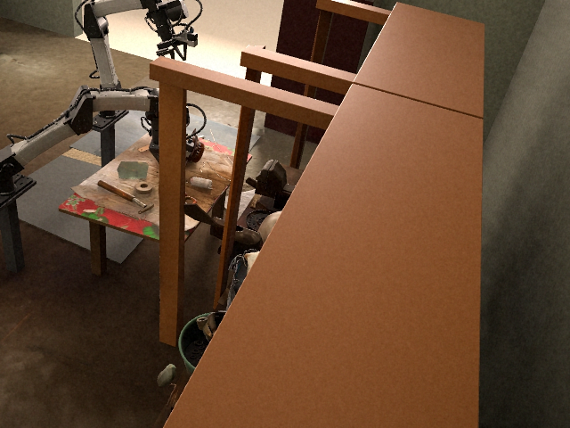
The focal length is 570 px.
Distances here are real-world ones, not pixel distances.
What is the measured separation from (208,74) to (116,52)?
2.615 meters

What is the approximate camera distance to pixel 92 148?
2722 millimetres

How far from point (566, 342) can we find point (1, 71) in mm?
3139

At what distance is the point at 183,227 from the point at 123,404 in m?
0.551

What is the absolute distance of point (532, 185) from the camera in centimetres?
202.9

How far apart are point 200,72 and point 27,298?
3.577 feet

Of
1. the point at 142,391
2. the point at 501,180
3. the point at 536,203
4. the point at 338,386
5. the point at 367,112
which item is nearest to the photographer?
the point at 338,386

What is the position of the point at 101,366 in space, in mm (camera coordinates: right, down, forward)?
(-570, 471, 1766)

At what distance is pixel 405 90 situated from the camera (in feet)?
4.579

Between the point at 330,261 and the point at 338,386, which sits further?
the point at 330,261

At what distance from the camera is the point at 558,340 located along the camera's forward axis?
1.361m

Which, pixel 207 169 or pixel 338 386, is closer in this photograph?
pixel 338 386

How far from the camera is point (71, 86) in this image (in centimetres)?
321.1

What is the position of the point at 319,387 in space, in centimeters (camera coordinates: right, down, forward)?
(3.9, 19.6, 64.5)

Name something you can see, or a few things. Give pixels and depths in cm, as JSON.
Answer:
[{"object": "green sandpaper sheet", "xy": [126, 170], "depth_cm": 205.0}]

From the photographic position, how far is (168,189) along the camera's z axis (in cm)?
154.8

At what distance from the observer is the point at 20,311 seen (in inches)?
74.14

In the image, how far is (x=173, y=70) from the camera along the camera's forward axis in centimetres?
132.9
